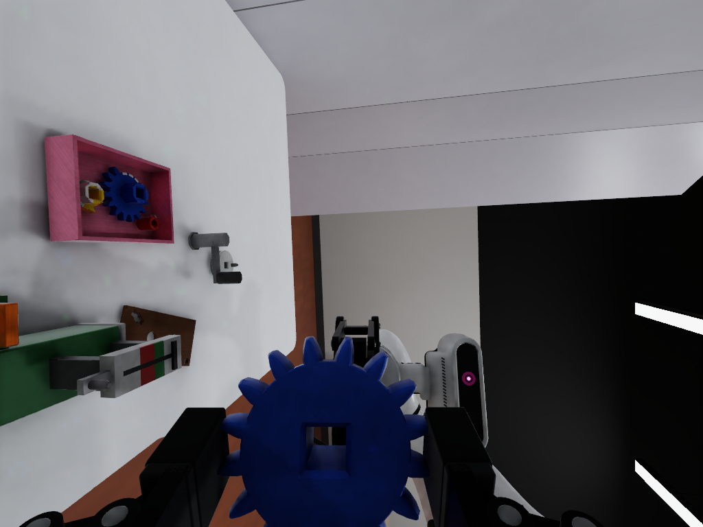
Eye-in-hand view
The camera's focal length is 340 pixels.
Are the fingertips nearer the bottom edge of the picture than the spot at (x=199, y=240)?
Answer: yes
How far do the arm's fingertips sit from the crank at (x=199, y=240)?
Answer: 372 millimeters
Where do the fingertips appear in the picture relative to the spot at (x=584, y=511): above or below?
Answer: above
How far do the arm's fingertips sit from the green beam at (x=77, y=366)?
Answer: 199 millimeters
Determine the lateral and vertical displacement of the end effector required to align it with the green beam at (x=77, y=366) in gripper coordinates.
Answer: left by 155 millimeters, down by 45 millimeters
